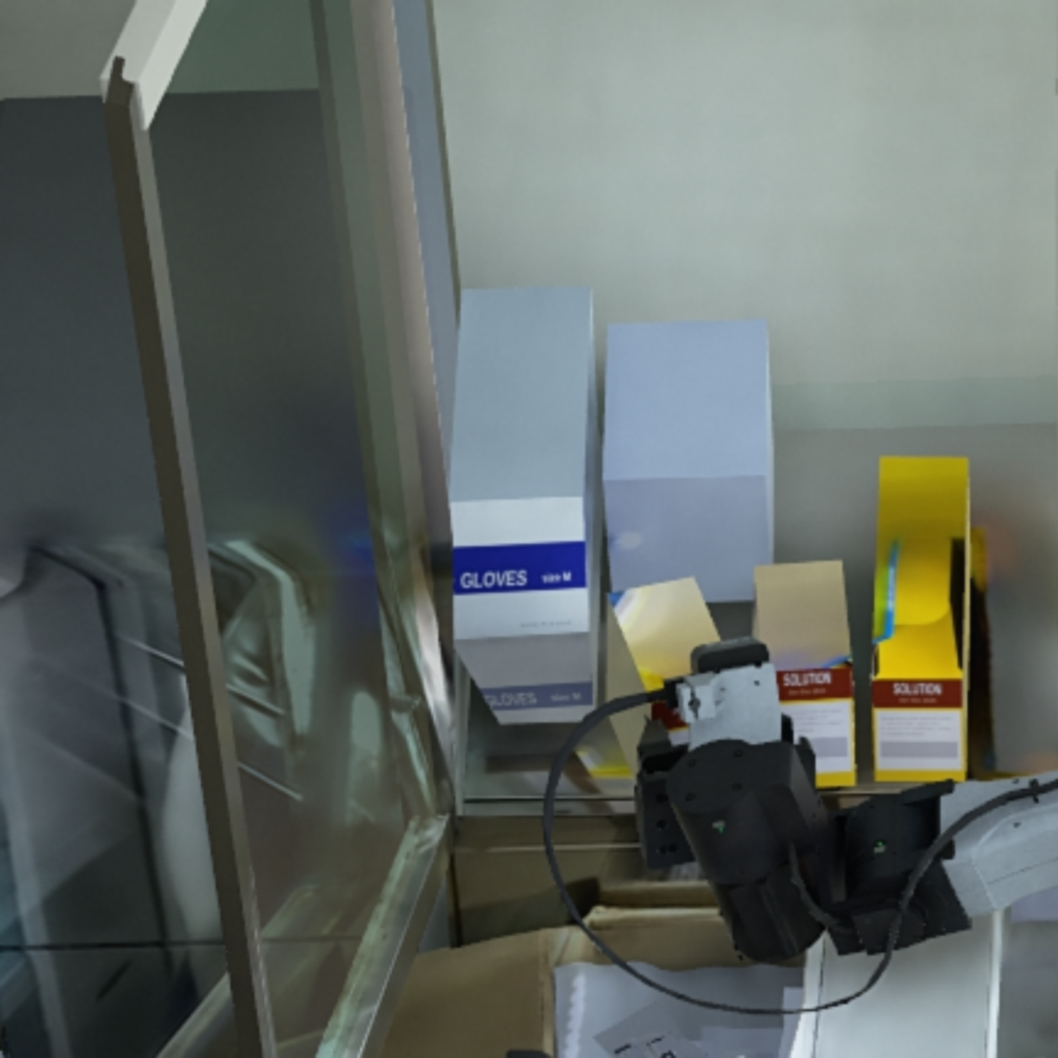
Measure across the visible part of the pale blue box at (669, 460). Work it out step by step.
Actual span ≈ 10.8 cm
Opposite edges: (602, 460), (773, 460)
Apparent span = 773 − 602 = 171 px
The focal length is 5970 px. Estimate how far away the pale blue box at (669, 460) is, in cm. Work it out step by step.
Distance = focal length × actual span ÷ apparent span = 5970 × 10.8 ÷ 171 = 377.1 cm
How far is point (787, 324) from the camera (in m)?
3.809
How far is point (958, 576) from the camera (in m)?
3.562
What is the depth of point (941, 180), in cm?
373.4
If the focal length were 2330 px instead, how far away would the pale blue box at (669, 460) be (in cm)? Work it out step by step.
Distance = focal length × actual span ÷ apparent span = 2330 × 10.8 ÷ 171 = 147.2 cm
